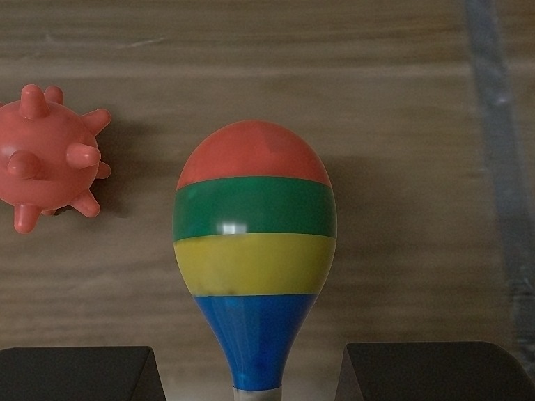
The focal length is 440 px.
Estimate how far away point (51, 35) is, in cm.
26.0
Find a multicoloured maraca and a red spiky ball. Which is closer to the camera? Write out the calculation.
Multicoloured maraca: pixel (237, 204), depth ≈ 12.8 cm
Red spiky ball: pixel (67, 161), depth ≈ 18.8 cm
Compare the depths: 12.8 < 18.8
Answer: multicoloured maraca
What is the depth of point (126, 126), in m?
0.243
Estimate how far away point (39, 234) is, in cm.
22.6
